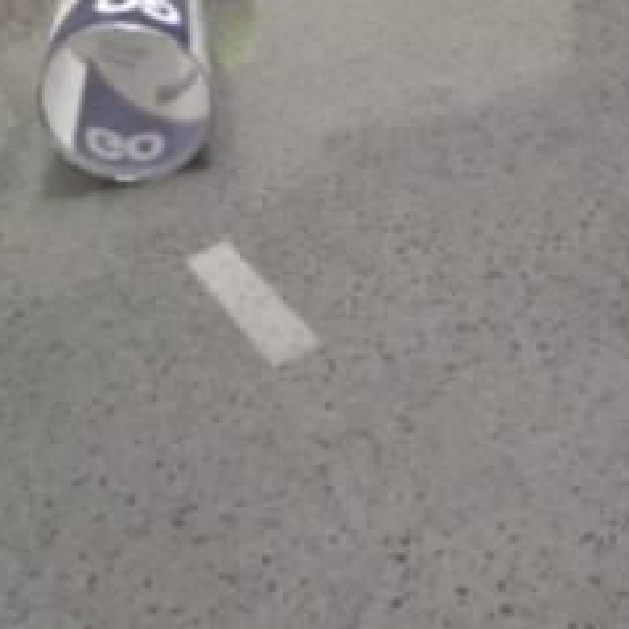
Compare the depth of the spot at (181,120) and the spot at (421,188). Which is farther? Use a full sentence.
In terms of distance to the camera, between the spot at (181,120) and the spot at (421,188) the larger belongs to the spot at (181,120).

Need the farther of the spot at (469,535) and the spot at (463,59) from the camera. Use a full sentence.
For the spot at (469,535) versus the spot at (463,59), the deeper object is the spot at (463,59).

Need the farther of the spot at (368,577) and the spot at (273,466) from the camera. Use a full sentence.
In this photo, of the spot at (368,577) and the spot at (273,466), the more distant one is the spot at (273,466).

